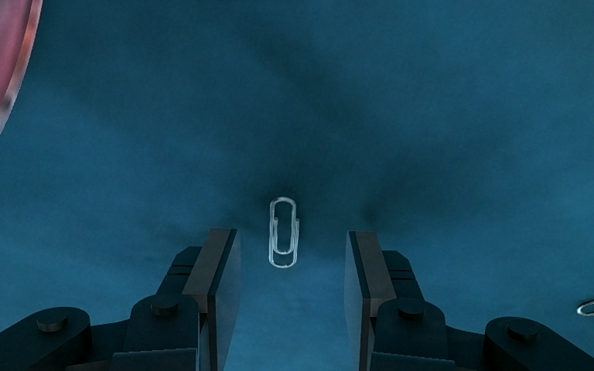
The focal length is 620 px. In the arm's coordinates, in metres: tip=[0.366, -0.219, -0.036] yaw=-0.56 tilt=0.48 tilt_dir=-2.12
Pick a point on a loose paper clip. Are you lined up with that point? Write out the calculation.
Loose paper clip: pixel (273, 220)
Spot straight below the gripper: (293, 238)
Offset right in the picture ≈ -0.005 m
Offset up in the picture ≈ 0.006 m
Picture right, in the arm's axes = (cos(yaw), sin(yaw)) = (cos(-0.56), sin(-0.56)) = (0.847, -0.531)
Picture up, in the arm's axes = (-sin(yaw), cos(yaw)) = (0.531, 0.847)
Move = offset right × picture right + offset up × picture up = -0.005 × (0.847, -0.531) + 0.006 × (0.531, 0.847) = (-0.001, 0.008) m
Target = tip + move = (0.366, -0.219) + (-0.001, 0.008) = (0.365, -0.211) m
Length of the move = √((-0.001)² + 0.008²) = 0.008 m
Lined up (within 0.02 m)? 0.008 < 0.02, so yes
